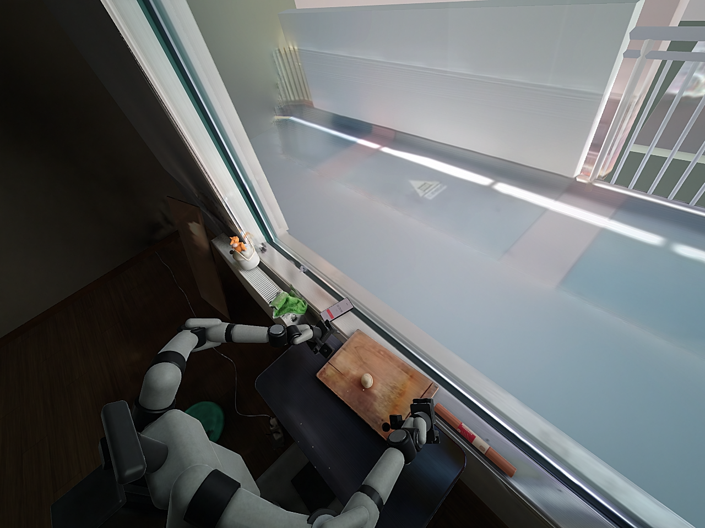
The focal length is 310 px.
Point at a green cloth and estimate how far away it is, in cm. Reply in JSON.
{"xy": [294, 305], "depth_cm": 153.8}
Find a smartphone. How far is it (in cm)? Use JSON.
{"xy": [335, 314], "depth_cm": 145.6}
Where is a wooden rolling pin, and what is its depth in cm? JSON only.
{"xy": [499, 458], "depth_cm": 95.2}
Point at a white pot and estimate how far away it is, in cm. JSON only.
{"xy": [243, 259], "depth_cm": 171.6}
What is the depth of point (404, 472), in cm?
100.3
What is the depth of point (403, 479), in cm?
99.0
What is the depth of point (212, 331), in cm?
106.1
